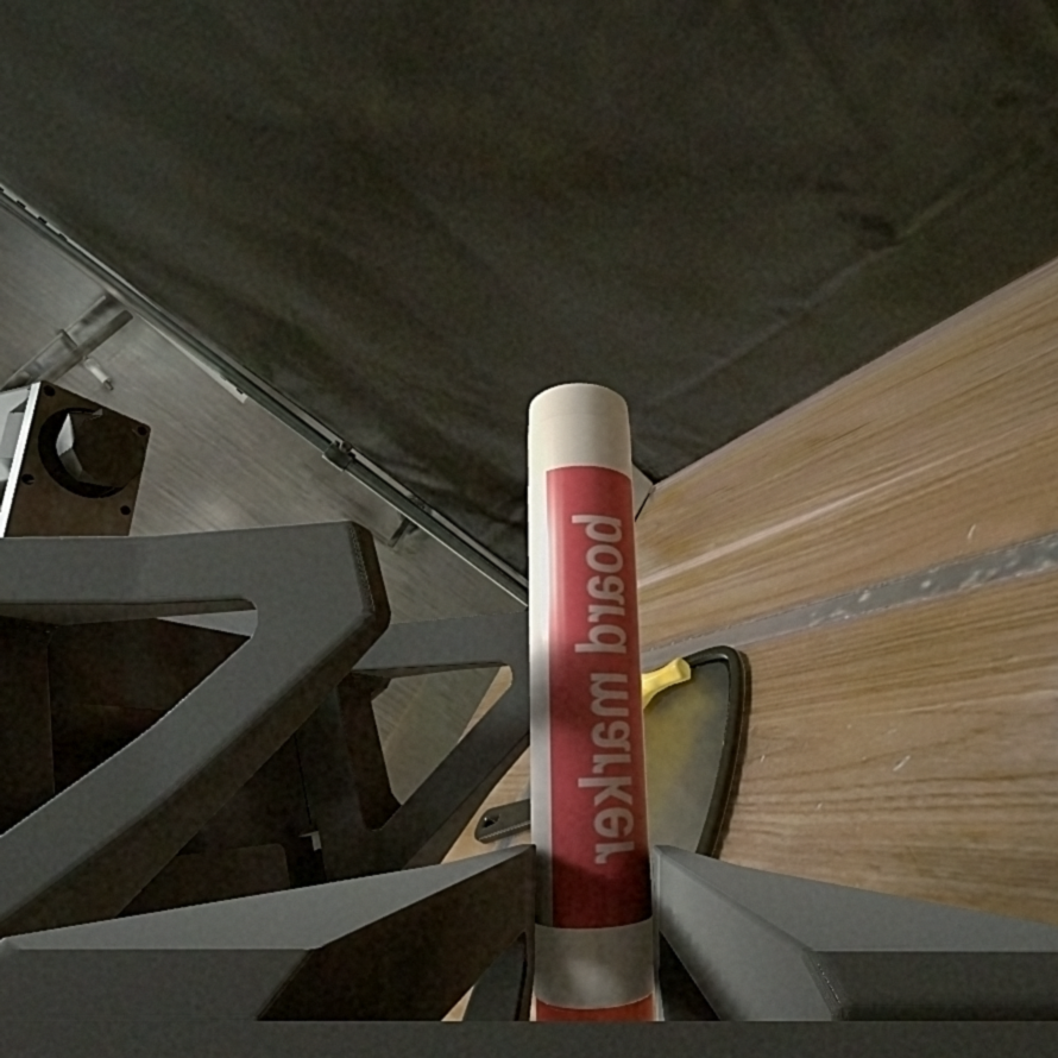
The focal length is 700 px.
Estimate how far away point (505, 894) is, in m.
0.077
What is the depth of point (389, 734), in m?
1.908
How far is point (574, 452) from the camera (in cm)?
11.3
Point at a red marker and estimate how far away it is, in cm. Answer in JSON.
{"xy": [591, 762], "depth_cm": 10.2}
